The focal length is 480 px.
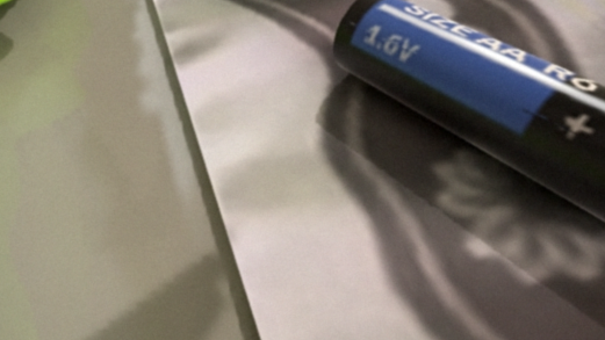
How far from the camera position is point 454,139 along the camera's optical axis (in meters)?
0.078

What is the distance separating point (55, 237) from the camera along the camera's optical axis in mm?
70

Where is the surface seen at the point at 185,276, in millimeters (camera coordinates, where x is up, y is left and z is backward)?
(-15, 17, -66)

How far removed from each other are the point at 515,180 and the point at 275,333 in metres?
0.040

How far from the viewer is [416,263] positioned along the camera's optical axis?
6.5 cm

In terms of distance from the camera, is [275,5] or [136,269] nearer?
[136,269]

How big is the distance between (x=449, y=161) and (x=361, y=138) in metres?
0.013

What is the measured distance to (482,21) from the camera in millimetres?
98

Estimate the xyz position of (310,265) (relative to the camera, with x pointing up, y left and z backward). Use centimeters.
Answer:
(-1.2, -0.1, -6.4)

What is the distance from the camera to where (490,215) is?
0.069m

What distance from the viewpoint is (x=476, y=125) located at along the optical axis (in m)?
0.068

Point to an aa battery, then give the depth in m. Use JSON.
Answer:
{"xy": [459, 67], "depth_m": 0.069}

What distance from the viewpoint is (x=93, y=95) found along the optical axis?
0.092 metres

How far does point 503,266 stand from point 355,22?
41mm

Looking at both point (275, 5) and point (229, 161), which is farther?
point (275, 5)

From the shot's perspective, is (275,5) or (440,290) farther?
(275,5)

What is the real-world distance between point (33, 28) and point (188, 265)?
0.265ft

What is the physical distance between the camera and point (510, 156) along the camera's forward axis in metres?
0.067
